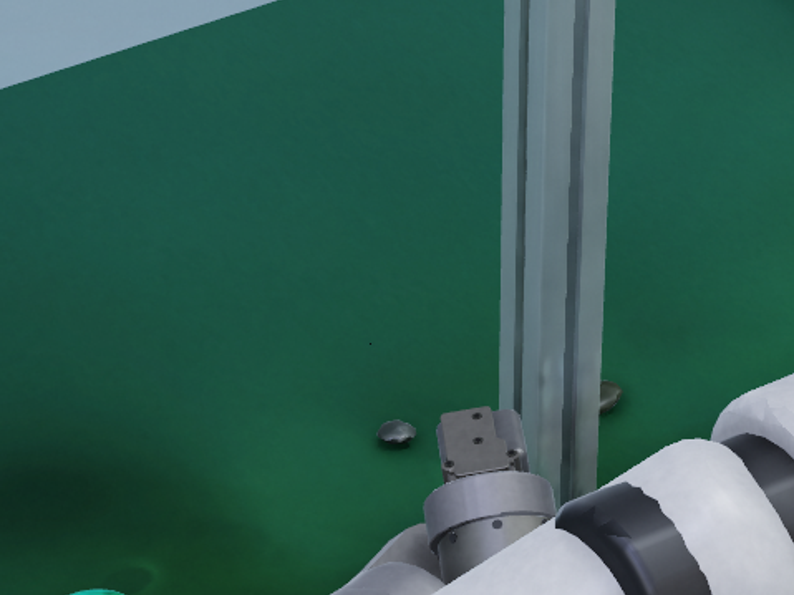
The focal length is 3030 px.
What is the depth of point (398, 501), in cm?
182.9
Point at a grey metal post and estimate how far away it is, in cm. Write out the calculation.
Position in the image: (551, 143)
Edges: (502, 99), (611, 103)
Size in pixels = sqrt((611 - 502)^2 + (103 - 99)^2) = 109 px
Actual size ≈ 5.8 cm
Depth = focal length * actual size / size in pixels = 3030 * 5.8 / 109 = 161.2 cm
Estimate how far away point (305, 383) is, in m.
1.919
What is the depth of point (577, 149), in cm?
159.0
